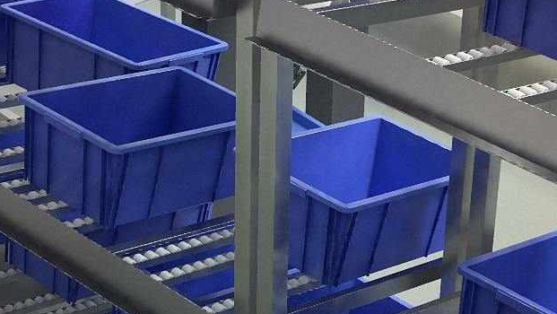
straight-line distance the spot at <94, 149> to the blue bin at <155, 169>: 16 cm.
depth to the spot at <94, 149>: 389 cm.
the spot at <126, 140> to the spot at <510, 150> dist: 179 cm.
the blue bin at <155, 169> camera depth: 396 cm.
